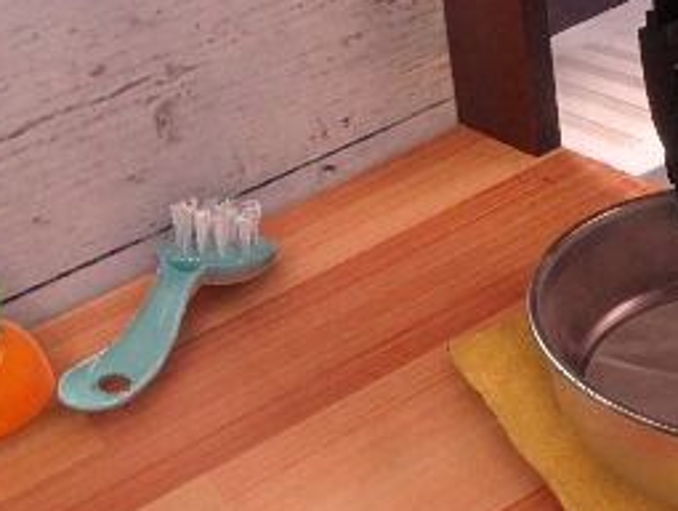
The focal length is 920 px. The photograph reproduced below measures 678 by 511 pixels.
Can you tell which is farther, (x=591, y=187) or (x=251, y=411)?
(x=591, y=187)

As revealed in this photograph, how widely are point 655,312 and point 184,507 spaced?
0.434 feet

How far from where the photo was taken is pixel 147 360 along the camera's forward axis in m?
0.28

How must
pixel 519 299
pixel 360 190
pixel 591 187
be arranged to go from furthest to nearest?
pixel 360 190
pixel 591 187
pixel 519 299

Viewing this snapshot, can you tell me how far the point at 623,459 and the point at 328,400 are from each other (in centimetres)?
8.8

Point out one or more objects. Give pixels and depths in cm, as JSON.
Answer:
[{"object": "brush", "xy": [182, 267], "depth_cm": 29.6}]

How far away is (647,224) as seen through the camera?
245 millimetres

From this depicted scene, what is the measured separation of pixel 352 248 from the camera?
32.1cm

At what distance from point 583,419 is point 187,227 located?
0.15 meters

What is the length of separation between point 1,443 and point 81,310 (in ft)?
0.21

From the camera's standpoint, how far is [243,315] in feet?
0.98

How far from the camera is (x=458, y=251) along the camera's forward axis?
0.31m

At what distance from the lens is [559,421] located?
8.78 inches

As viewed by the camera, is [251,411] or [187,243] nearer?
[251,411]

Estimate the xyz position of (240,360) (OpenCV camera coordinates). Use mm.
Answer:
(-30, 32, 280)

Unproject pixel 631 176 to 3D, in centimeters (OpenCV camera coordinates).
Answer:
(9.9, -2.6, 32.6)

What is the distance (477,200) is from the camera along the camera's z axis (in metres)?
0.33

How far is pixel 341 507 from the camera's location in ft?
0.74
